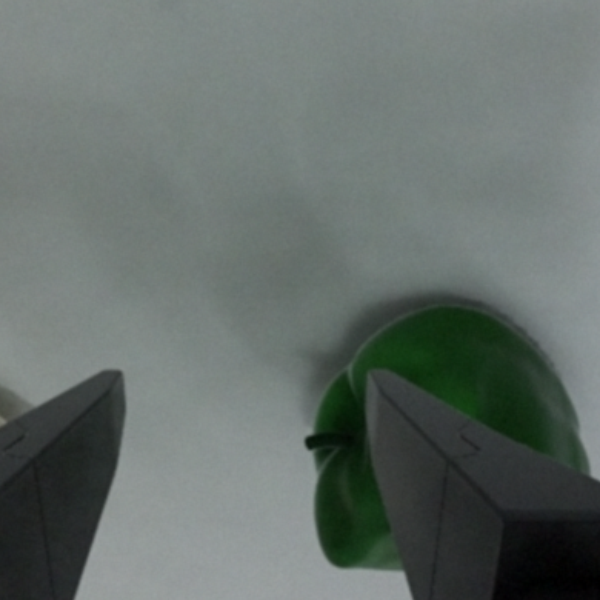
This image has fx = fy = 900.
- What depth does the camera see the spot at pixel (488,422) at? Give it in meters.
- 0.26 metres
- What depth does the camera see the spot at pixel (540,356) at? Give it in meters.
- 0.30 metres
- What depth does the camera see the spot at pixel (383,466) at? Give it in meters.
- 0.17 metres
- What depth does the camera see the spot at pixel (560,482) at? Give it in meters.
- 0.12 metres
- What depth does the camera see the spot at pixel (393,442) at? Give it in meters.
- 0.16 metres
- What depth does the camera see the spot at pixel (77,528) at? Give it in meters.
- 0.15 metres
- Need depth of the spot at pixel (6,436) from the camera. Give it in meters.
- 0.14 metres
